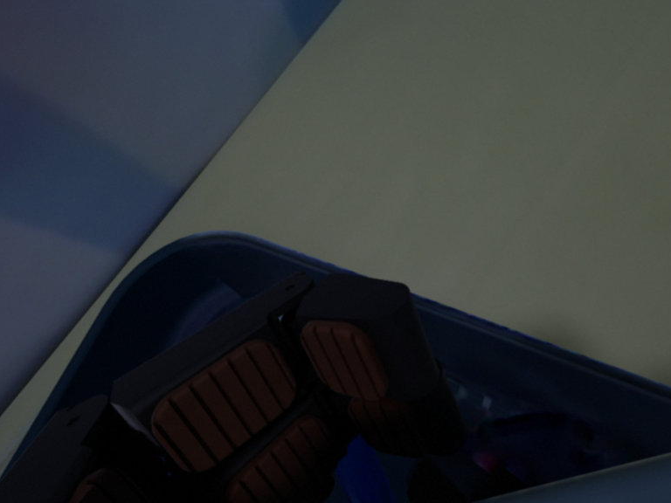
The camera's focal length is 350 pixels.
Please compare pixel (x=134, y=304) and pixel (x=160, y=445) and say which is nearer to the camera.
pixel (x=160, y=445)

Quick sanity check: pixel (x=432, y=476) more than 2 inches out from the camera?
yes

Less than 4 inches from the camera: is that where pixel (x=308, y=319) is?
yes

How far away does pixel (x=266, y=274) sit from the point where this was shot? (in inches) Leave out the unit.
6.7

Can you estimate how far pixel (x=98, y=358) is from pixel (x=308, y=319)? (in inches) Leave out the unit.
5.0

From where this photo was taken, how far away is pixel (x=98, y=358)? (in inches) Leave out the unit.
5.9

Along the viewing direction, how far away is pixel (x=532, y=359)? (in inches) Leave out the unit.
4.3

